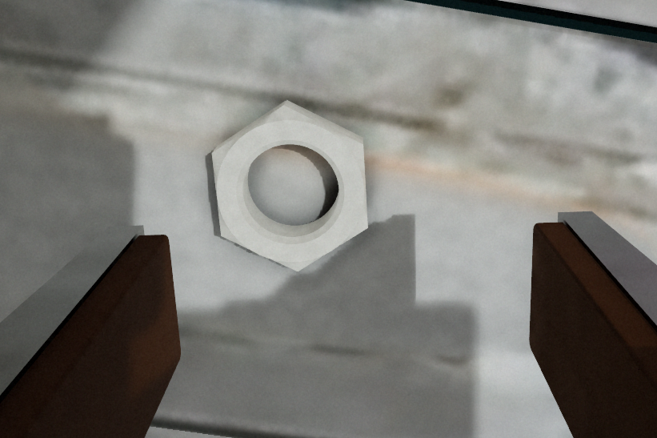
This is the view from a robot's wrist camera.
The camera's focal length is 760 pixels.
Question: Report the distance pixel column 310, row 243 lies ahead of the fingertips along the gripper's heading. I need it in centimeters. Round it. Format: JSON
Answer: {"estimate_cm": 4}

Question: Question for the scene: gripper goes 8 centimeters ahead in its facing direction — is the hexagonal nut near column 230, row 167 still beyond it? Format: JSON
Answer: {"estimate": false}

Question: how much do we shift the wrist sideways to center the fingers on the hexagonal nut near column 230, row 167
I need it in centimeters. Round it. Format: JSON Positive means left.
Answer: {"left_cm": 2}

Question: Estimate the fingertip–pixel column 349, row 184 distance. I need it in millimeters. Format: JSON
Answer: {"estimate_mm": 38}

